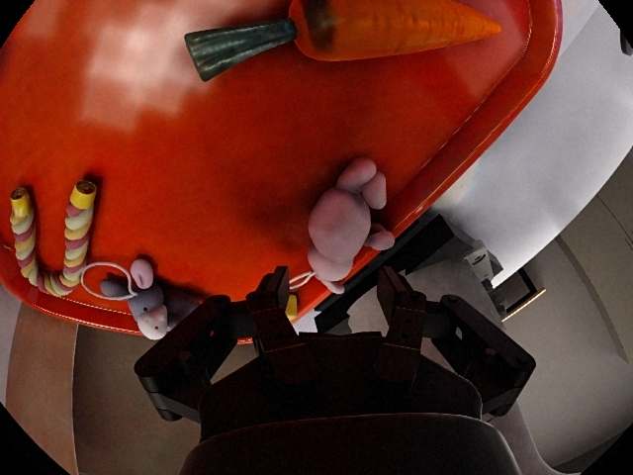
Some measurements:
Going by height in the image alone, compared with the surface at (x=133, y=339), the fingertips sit higher.
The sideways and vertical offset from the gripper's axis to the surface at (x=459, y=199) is 11.6 centimeters to the right and 4.7 centimeters up.
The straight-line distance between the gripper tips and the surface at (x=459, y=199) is 14.0 centimeters.
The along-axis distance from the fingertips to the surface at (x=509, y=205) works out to 10.1 centimeters.
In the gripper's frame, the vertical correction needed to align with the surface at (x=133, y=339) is 11.6 centimeters down.
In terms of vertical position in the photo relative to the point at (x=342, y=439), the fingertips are further up.
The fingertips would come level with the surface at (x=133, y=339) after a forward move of 4.5 centimeters.
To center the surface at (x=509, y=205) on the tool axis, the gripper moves 21.3 centimeters to the right and 4.2 centimeters up.
